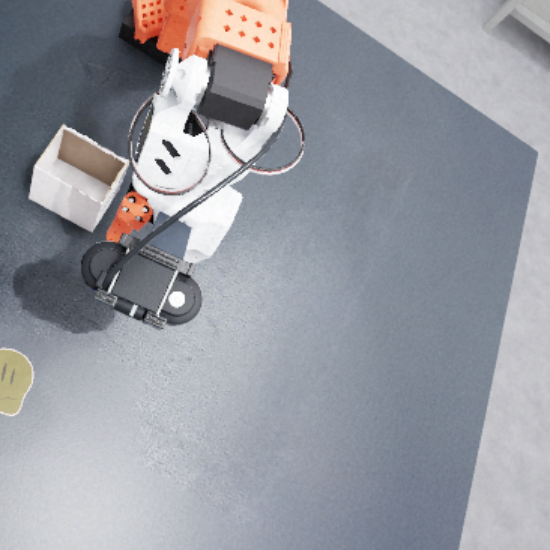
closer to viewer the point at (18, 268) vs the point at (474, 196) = The point at (18, 268)
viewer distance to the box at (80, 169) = 482 mm
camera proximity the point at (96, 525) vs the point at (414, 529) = The point at (96, 525)
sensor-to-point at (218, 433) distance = 458 mm
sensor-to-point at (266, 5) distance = 317 mm
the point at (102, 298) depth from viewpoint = 280 mm
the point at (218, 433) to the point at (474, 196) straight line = 432 mm
